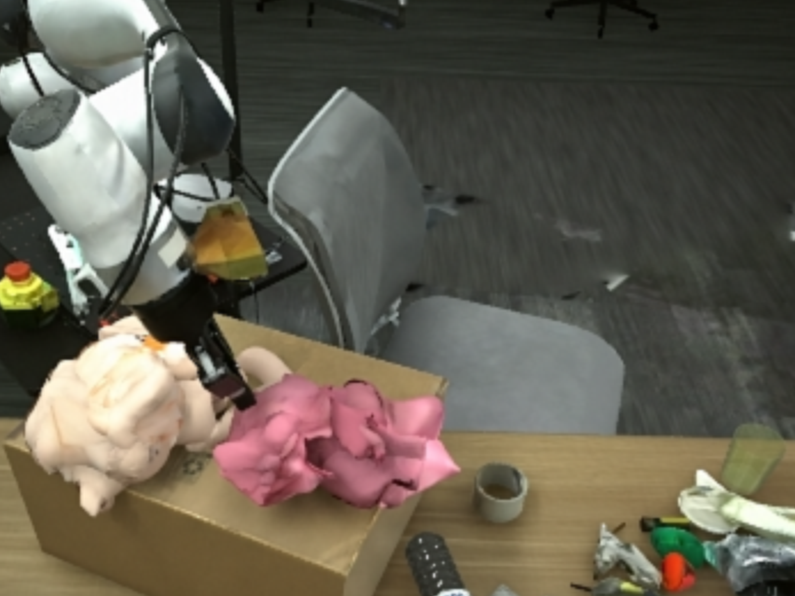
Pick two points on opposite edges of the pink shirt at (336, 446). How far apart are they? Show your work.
Actual size ~ 12.0 cm
Edge pixels: (335, 496), (338, 387)
Size in the image = sqrt((338 - 335)**2 + (496 - 387)**2) = 109 px
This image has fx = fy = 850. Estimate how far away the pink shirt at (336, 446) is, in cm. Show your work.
Depth = focal length * actual size / size in the image = 850 * 12.0 / 109 = 93.6 cm
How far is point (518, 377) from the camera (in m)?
1.750
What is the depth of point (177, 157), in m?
0.700
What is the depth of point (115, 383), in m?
0.955
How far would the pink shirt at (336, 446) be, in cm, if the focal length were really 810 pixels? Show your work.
Depth = focal length * actual size / size in the image = 810 * 12.0 / 109 = 89.2 cm
